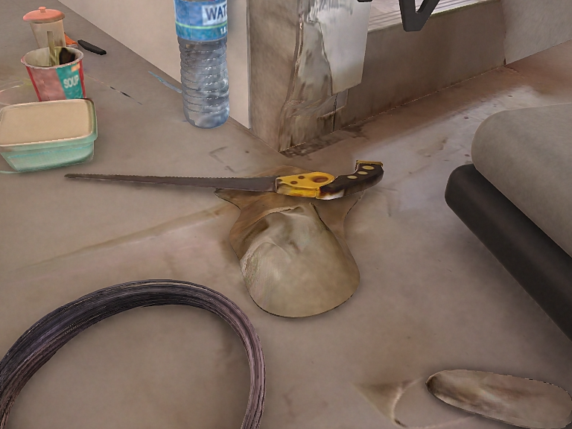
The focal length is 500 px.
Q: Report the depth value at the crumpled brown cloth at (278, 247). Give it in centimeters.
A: 61.2 centimetres
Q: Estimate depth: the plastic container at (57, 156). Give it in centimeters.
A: 81.4 centimetres
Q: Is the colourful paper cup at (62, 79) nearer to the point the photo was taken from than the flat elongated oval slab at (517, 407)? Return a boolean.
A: False
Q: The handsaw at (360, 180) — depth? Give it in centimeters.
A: 75.5 centimetres
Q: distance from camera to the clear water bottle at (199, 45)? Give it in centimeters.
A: 84.6 centimetres
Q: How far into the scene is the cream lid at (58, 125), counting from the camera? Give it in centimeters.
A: 83.7 centimetres
